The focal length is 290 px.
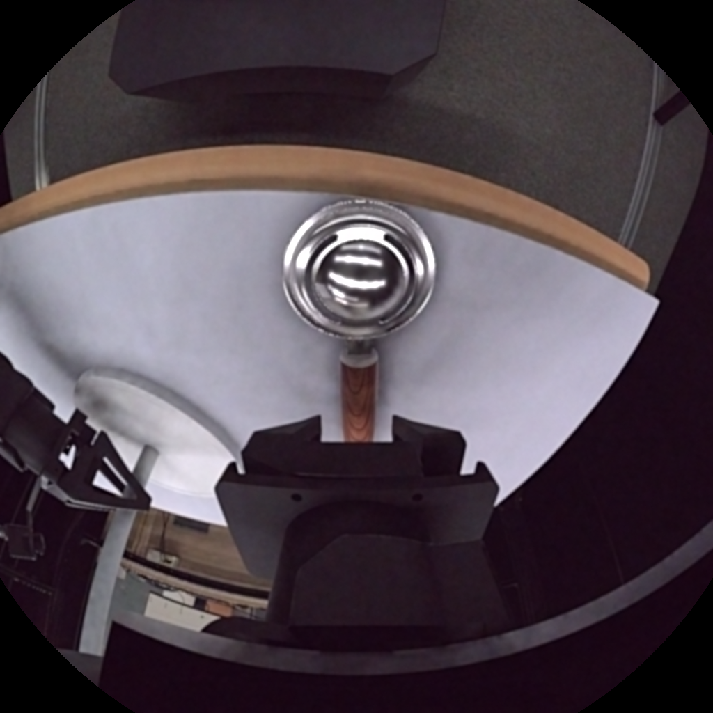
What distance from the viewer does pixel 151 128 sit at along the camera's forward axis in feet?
1.495

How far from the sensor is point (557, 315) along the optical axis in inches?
6.19

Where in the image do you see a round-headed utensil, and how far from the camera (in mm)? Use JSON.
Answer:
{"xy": [361, 262], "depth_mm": 115}

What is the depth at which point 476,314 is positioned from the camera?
0.520 feet

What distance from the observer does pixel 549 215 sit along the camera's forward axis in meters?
0.135

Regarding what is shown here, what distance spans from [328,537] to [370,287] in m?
0.096

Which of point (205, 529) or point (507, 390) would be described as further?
point (205, 529)

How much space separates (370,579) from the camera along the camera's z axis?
2.02 inches

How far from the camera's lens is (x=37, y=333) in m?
0.155

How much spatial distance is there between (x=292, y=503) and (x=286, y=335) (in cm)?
10.3

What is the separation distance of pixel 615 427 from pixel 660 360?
40.2 cm

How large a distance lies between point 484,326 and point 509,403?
0.085 meters

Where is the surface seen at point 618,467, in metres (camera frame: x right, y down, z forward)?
(1.211, 0.513, 0.874)

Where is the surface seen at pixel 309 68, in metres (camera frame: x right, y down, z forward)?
(-0.074, -0.452, 0.288)

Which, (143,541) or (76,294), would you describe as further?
(143,541)

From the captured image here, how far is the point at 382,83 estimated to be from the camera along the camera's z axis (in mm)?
338

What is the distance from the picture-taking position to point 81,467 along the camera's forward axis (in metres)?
0.138

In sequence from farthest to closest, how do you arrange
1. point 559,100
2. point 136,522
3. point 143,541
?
point 136,522, point 143,541, point 559,100
